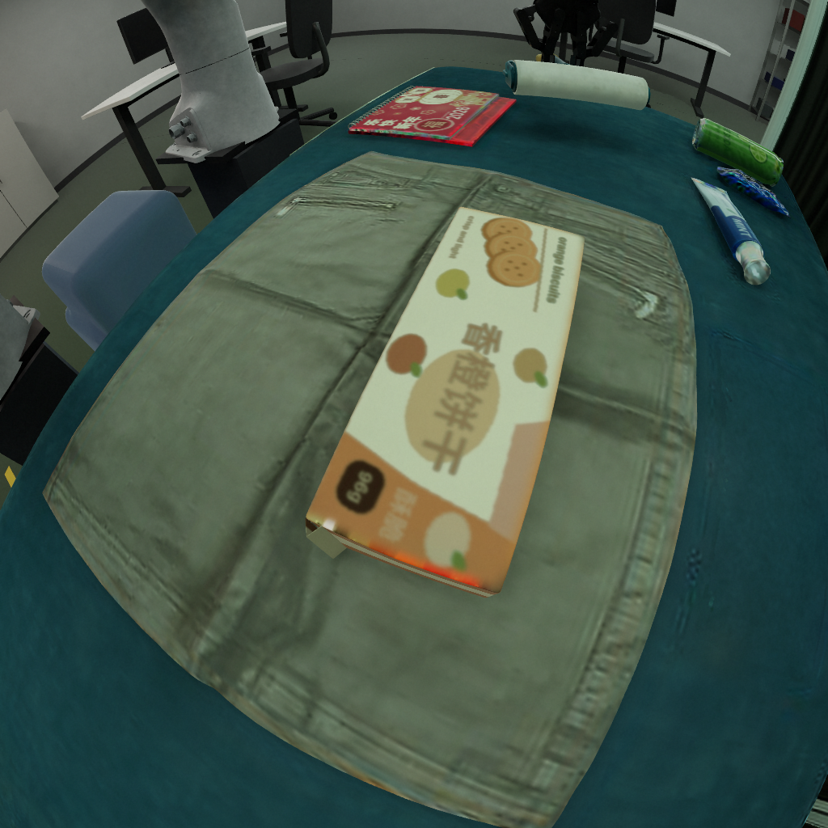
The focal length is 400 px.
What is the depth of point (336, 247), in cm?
31.9
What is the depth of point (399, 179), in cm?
36.7
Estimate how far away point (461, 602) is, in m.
0.19
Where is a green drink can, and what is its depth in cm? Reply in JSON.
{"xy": [732, 144], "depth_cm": 36.5}
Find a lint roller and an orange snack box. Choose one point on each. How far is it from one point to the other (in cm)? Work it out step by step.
Lint roller: at (553, 81), depth ≈ 31.6 cm
Orange snack box: at (427, 504), depth ≈ 16.2 cm
Offset in the image plane ≈ 42.5 cm
Depth offset = 31.6 - 16.2 = 15.4 cm
Straight-line distance = √(offset in the image plane² + depth offset²) = √(42.5² + 15.4²) = 45.2 cm
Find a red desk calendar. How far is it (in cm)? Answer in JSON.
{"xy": [437, 115], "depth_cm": 44.4}
